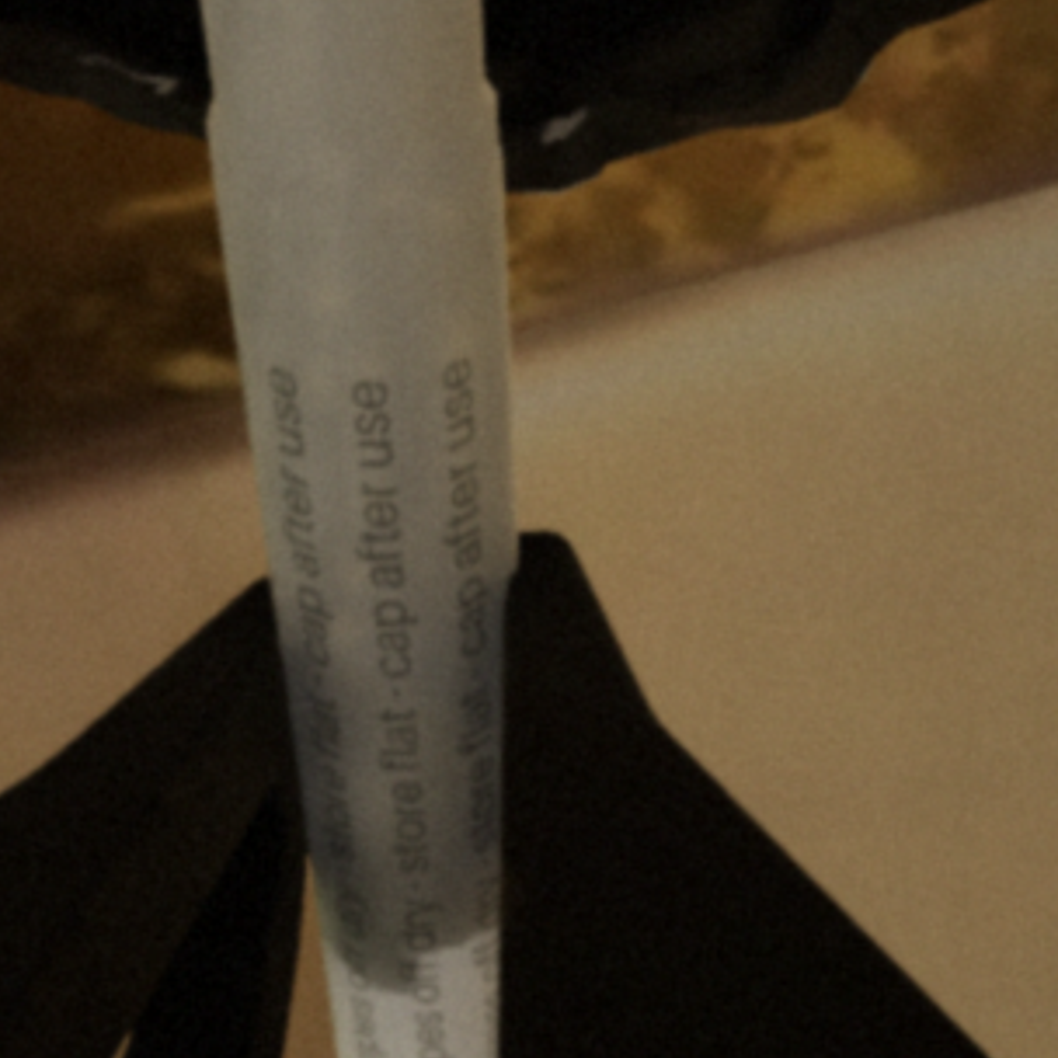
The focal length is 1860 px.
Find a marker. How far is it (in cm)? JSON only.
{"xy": [395, 450], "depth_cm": 10.4}
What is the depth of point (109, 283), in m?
0.724
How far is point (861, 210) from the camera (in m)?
0.698
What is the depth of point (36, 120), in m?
0.656
